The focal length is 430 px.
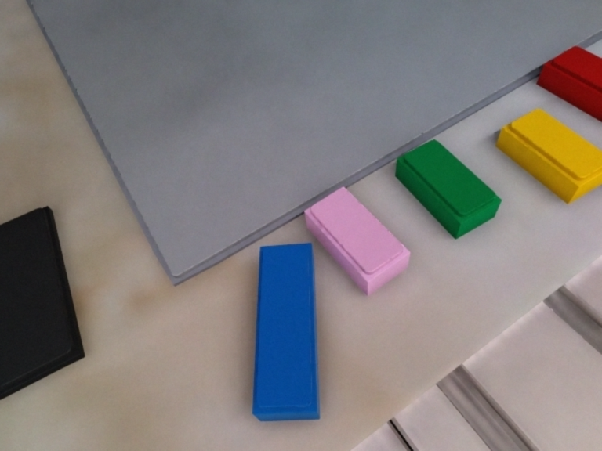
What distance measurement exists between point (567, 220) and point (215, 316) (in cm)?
11.3

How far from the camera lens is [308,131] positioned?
0.545ft

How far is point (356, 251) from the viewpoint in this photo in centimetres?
12.5

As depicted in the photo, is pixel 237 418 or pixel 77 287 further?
pixel 77 287

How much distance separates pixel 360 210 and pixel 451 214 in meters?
0.027

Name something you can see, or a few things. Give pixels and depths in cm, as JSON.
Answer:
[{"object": "blue toy block", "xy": [277, 332], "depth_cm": 11.4}, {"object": "light pink building block", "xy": [362, 250], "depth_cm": 12.5}, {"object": "green toy block", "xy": [449, 189], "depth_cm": 13.4}, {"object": "yellow toy brick", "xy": [556, 166], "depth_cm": 13.6}]

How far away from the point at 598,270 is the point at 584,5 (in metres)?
0.134

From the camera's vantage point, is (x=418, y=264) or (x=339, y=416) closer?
(x=339, y=416)

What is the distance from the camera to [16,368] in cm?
12.4

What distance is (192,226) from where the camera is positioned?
0.147 metres

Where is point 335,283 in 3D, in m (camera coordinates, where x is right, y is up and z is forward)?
(0.011, -0.018, 0.133)

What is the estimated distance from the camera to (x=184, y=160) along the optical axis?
0.165 meters

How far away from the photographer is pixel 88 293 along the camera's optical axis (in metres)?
0.141

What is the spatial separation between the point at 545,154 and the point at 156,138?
0.142 metres

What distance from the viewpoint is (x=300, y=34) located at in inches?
8.00

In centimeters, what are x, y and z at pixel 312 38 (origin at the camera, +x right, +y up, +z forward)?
(0.5, 8.7, 20.0)

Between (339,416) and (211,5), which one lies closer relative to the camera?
(339,416)

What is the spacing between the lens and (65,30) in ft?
0.753
